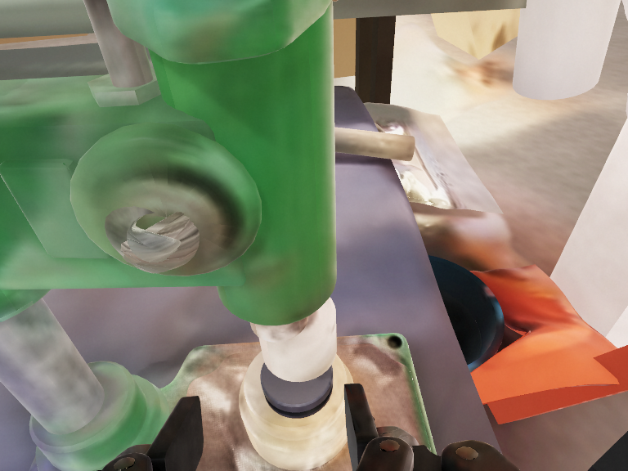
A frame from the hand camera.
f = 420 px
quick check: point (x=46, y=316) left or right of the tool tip left
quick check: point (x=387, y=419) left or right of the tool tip right
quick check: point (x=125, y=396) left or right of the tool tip left
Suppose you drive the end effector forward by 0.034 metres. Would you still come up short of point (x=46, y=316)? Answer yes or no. No.
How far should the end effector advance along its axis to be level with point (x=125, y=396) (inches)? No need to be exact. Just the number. 2
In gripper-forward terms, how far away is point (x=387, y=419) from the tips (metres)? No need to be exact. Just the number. 0.06
